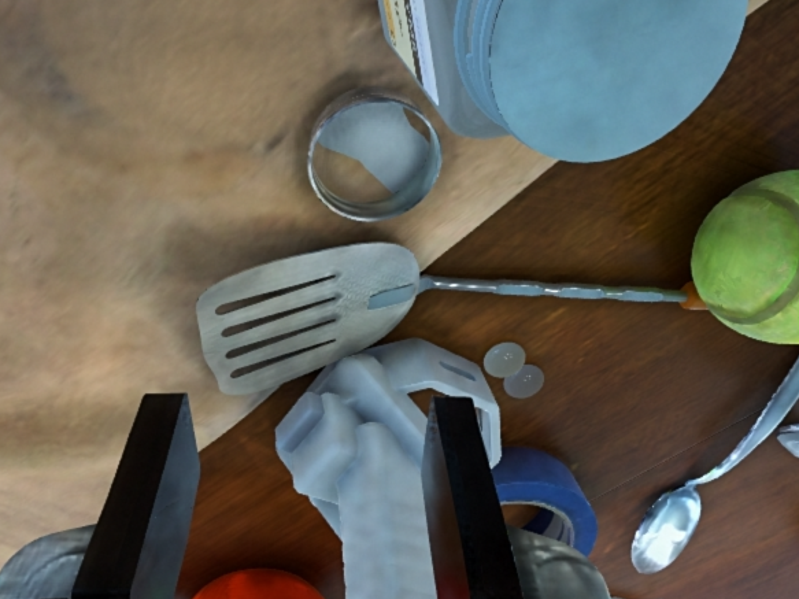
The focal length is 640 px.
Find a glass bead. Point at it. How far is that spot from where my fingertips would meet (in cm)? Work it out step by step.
Where the fingertips would meet: at (307, 426), depth ≈ 11.6 cm
Glass bead: at (506, 362), depth ≈ 28.6 cm
Forward = object depth − fingertip depth = 28.6 − 11.6 = 17.0 cm
Right of the fingertips ≈ 8.3 cm
Down from the fingertips ≈ 0.0 cm
Distance = √(forward² + right² + down²) = √(17.0² + 8.3² + 0.0²) = 18.9 cm
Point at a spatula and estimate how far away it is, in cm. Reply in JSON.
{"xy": [359, 315], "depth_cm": 25.2}
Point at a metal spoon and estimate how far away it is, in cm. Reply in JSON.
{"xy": [662, 516], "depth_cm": 38.8}
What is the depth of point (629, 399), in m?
0.33
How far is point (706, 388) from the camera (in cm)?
33.2
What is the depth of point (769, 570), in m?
0.48
